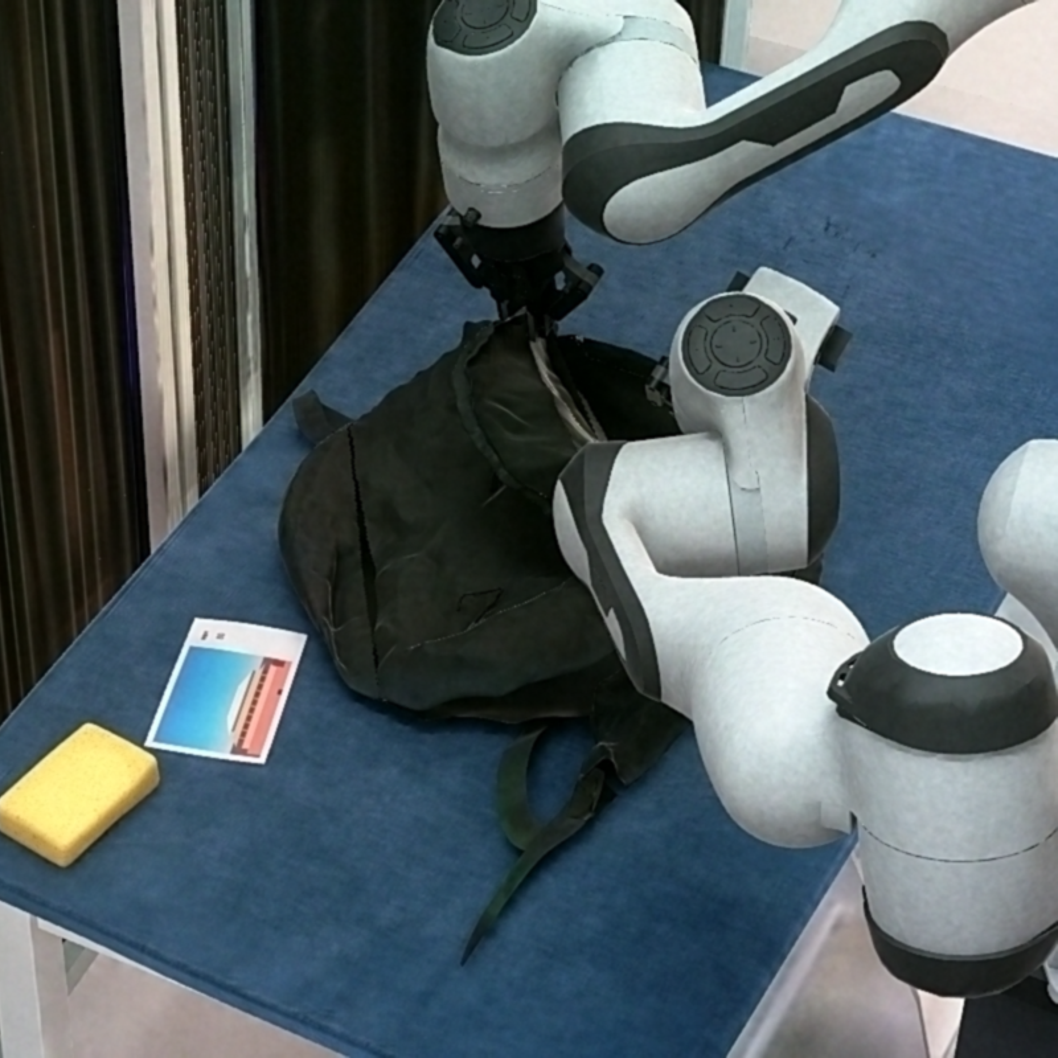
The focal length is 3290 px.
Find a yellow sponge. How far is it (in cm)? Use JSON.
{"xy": [103, 794], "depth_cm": 233.9}
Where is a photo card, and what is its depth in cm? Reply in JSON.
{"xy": [210, 709], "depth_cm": 243.5}
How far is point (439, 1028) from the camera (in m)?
2.21
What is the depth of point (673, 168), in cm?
210.0
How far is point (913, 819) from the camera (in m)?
1.74
